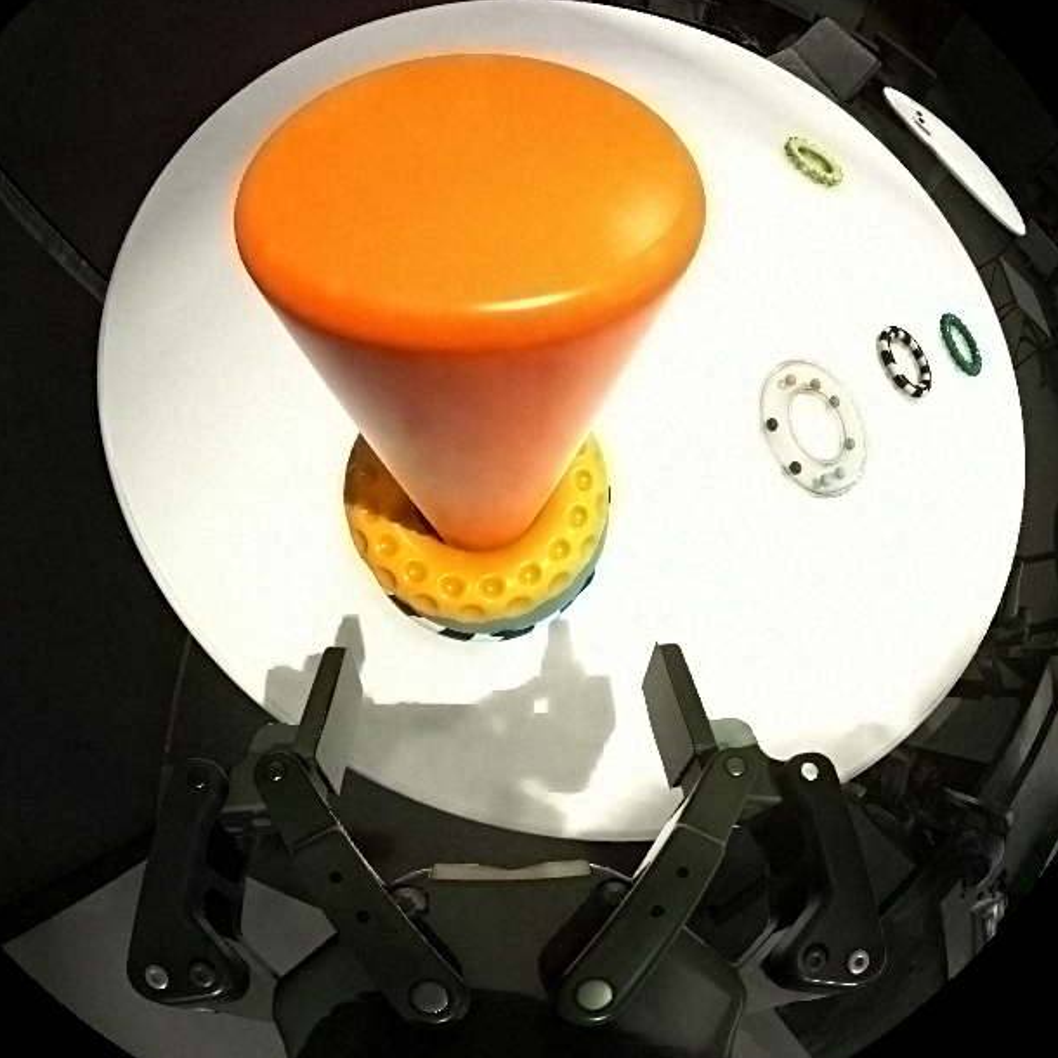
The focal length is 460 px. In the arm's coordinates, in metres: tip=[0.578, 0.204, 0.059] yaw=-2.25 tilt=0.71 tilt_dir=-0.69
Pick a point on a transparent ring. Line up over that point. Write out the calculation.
Transparent ring: pixel (805, 378)
Spot straight below the gripper: (500, 634)
Gap right in the picture ≈ 0.175 m
Gap up in the picture ≈ 0.124 m
Picture right, in the arm's axes = (cos(yaw), sin(yaw)) = (cos(-2.25), sin(-2.25)) = (-0.628, -0.778)
Picture up, in the arm's axes = (-sin(yaw), cos(yaw)) = (0.778, -0.628)
Move = gap right · picture right + gap up · picture up = 0.175 · (-0.628, -0.778) + 0.124 · (0.778, -0.628) = (-0.013, -0.214) m
Goal = tip + move = (0.578, 0.204) + (-0.013, -0.214) = (0.565, -0.010) m
Length of the move = √((-0.013)² + (-0.214)²) = 0.214 m
Lined up to begin with (within 0.02 m)? 0.214 ≥ 0.02, so no
